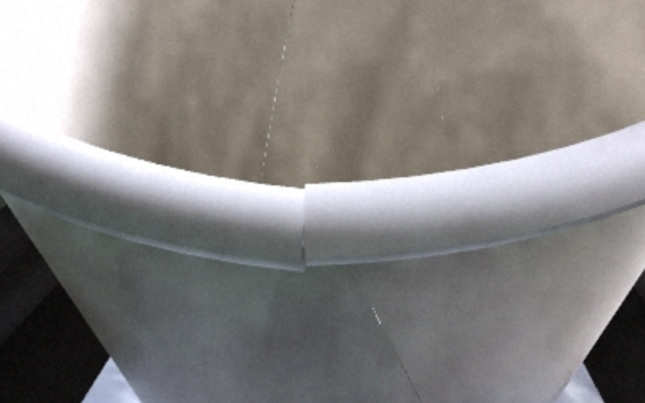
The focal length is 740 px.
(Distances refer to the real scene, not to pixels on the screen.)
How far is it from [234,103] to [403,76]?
0.94 inches

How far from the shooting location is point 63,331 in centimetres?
8.3

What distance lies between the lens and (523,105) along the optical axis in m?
0.094

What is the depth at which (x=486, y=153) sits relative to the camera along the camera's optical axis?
10.4 cm

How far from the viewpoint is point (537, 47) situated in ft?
0.291

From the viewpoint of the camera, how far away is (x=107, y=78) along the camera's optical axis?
3.29 inches

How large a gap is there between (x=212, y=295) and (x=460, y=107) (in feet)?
0.236

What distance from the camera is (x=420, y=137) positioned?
0.110 meters

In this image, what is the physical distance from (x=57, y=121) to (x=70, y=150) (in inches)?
1.90

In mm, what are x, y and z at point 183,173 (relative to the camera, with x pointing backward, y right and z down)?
(-29, -5, -1)

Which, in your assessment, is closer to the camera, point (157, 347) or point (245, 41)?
point (157, 347)

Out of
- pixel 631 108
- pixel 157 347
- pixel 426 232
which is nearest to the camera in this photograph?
pixel 426 232

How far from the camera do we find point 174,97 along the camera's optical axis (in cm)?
9.5

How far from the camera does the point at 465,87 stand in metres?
0.101

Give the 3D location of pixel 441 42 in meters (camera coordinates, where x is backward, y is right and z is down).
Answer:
(-0.099, 0.016, -0.021)

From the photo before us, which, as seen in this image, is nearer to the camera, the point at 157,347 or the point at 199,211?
the point at 199,211

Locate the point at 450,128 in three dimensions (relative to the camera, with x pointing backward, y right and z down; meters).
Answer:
(-0.106, 0.018, -0.010)

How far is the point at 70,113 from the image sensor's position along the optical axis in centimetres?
7.7

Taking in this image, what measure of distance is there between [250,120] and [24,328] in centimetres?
4.3

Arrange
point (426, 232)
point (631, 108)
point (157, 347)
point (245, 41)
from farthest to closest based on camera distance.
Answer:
point (245, 41) > point (631, 108) > point (157, 347) > point (426, 232)

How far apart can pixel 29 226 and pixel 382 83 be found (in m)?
0.068

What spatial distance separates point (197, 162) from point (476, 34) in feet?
0.135

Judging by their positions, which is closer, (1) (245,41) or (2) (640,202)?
(2) (640,202)
